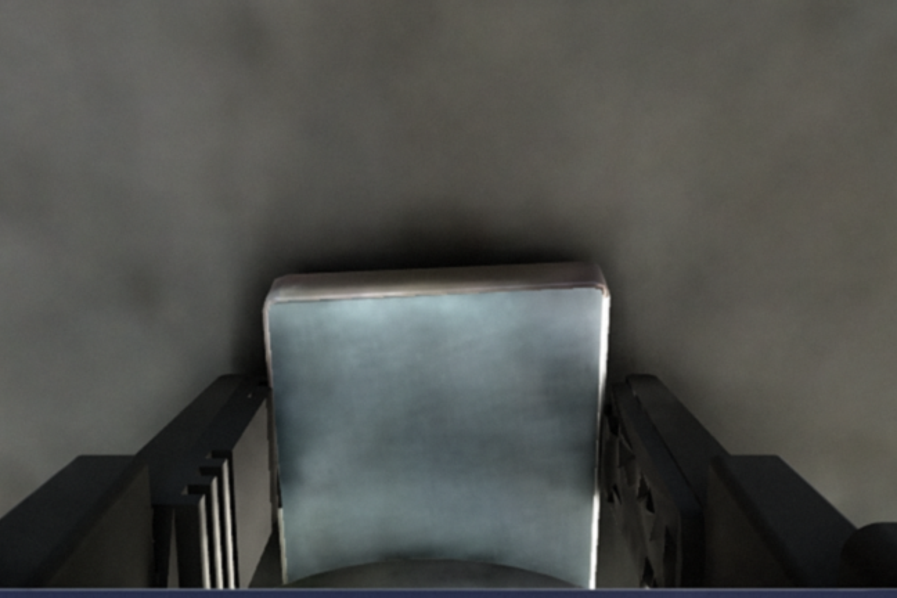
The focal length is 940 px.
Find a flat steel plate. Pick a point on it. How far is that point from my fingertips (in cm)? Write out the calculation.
Where the fingertips would meet: at (438, 438), depth ≈ 11.4 cm
Flat steel plate: at (508, 352), depth ≈ 10.6 cm
Ahead = object depth - fingertip depth = 10.6 - 11.4 = -0.8 cm
Right of the fingertips ≈ 0.8 cm
Down from the fingertips ≈ -1.1 cm
Distance = sqrt(ahead^2 + right^2 + down^2) = sqrt((-0.8)^2 + 0.8^2 + (-1.1)^2) = 1.6 cm
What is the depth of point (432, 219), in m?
0.108
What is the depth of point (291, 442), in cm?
11.0
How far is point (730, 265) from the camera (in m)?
0.110
